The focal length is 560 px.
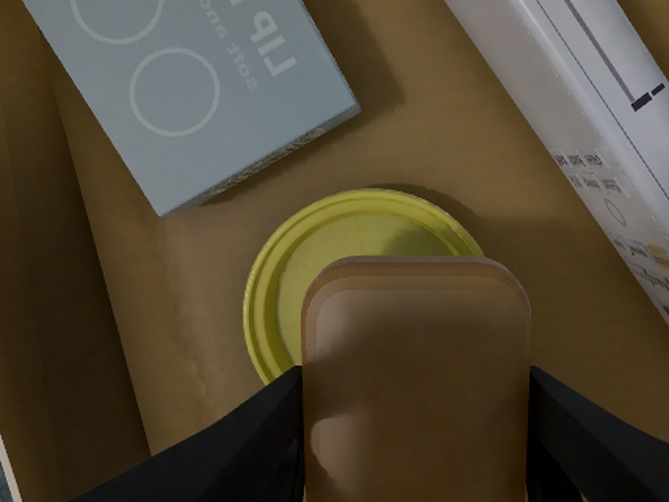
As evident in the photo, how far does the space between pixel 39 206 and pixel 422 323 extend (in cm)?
8.7

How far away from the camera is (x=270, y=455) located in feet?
0.27

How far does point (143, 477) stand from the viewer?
0.06m

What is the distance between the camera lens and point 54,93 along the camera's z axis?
0.14 metres

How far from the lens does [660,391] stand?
0.450 feet

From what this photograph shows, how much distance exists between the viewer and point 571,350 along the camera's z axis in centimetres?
13.8

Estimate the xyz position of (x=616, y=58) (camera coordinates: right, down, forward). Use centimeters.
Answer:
(4.5, -3.1, 8.6)

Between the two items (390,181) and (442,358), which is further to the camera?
(390,181)

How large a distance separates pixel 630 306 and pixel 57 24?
14.2 cm

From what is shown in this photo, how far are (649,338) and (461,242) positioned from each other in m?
0.06

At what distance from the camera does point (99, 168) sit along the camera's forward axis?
14.1 cm

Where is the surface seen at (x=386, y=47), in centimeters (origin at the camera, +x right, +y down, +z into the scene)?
(1.2, -4.7, 13.0)

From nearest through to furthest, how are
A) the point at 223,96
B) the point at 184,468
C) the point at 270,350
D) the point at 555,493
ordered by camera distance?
the point at 184,468, the point at 555,493, the point at 223,96, the point at 270,350

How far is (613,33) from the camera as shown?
0.09 metres

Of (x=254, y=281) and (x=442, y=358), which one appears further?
(x=254, y=281)

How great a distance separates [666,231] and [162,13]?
4.04 inches

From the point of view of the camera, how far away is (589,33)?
0.09 m
